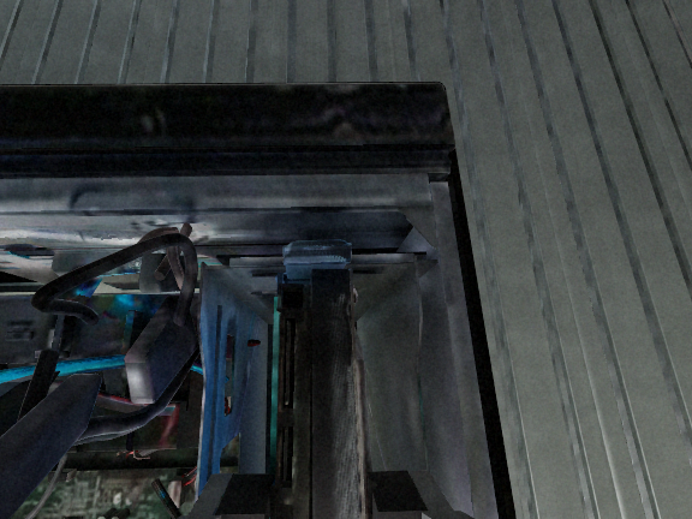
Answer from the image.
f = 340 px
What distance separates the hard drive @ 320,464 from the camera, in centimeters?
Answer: 7.5 cm
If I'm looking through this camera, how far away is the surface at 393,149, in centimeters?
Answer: 9.9 cm
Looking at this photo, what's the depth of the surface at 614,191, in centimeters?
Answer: 31.9 cm
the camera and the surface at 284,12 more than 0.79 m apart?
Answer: Nope
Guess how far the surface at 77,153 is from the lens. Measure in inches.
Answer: 3.5 in
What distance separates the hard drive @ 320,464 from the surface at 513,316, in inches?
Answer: 9.3 in
